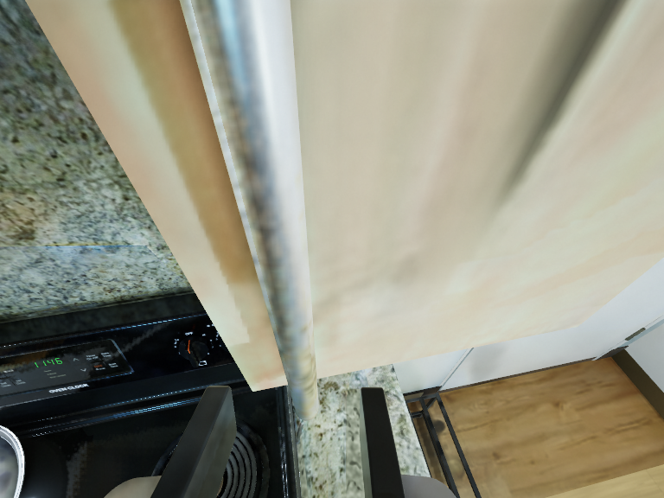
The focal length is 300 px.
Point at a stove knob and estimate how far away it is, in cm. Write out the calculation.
Pixel: (200, 350)
Edges: (185, 358), (204, 339)
Span in pixels = √((204 − 185)² + (358 − 339)²) = 27 px
True span ≈ 5.1 cm
Depth = focal length × true span ÷ span in pixels = 300 × 5.1 ÷ 27 = 56.7 cm
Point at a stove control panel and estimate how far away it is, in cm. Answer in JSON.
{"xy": [47, 373], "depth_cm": 52.1}
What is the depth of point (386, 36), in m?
0.067
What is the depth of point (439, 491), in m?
0.067
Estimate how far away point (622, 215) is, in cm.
13.7
